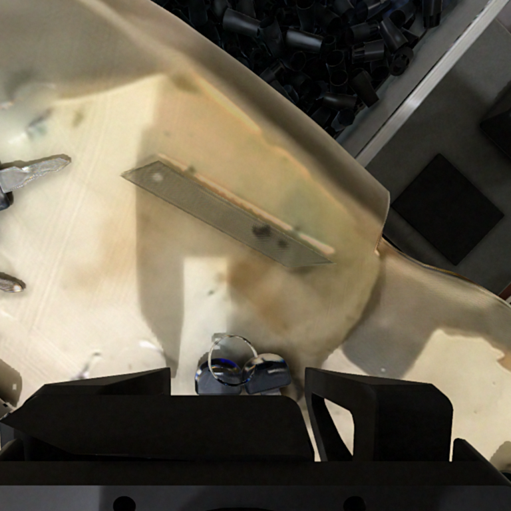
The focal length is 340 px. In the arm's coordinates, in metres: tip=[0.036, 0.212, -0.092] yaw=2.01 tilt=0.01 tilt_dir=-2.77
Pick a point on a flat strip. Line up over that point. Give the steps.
Flat strip: pixel (187, 199)
Going straight down, the gripper lands at: (237, 375)
Error right in the image ≈ -0.024 m
Error up in the image ≈ 0.088 m
Image right, in the arm's axes = (cos(yaw), sin(yaw)) = (cos(2.01), sin(2.01)) = (-0.425, 0.905)
Image up, in the arm's axes = (-sin(yaw), cos(yaw)) = (-0.905, -0.425)
Move = error right × image right + error up × image up = -0.024 × (-0.425, 0.905) + 0.088 × (-0.905, -0.425) = (-0.069, -0.059) m
Target = tip + move = (0.036, 0.212) + (-0.069, -0.059) = (-0.033, 0.153) m
Distance to move = √((-0.069)² + (-0.059)²) = 0.091 m
Lined up already (within 0.02 m)? 0.091 ≥ 0.02, so no
